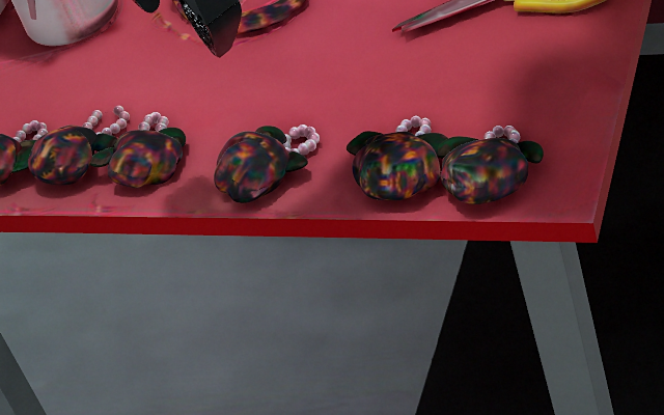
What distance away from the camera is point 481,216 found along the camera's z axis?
3.767ft

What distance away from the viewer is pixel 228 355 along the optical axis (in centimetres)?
213.9

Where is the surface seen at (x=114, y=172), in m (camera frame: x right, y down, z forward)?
(-0.159, -0.025, 1.254)

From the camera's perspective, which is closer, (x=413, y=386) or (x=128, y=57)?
(x=128, y=57)

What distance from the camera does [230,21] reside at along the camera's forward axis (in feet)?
3.509

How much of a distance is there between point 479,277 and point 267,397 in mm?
447

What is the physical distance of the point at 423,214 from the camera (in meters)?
1.164

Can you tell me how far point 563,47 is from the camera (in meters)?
1.258

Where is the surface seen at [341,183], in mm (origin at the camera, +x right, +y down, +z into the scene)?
(7, -17, 1210)

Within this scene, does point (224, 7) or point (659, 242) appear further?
point (659, 242)

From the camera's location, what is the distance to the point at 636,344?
5.255 ft

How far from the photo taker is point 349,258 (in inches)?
87.07

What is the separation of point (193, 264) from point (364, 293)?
259 mm

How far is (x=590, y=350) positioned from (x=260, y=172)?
0.295m

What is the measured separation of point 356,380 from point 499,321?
1.373ft

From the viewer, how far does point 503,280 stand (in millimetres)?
1708

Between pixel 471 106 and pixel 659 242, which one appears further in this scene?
pixel 659 242
